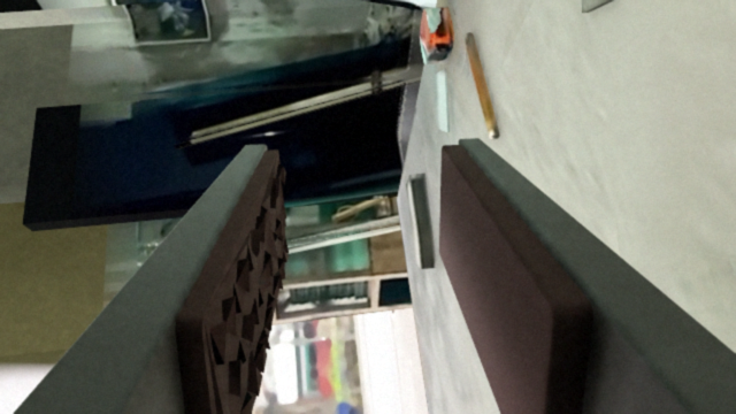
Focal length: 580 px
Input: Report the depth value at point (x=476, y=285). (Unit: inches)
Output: Somewhere near 2.8 in.
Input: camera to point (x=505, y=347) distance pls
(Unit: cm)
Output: Roughly 5.8 cm from the viewpoint.
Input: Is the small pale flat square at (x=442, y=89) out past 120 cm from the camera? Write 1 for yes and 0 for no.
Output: 0
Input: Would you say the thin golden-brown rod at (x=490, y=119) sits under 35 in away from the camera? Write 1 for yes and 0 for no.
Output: 1
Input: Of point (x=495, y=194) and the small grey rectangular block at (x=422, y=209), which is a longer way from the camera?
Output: It's the small grey rectangular block at (x=422, y=209).
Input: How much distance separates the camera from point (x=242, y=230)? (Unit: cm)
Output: I'd say 6.0 cm.
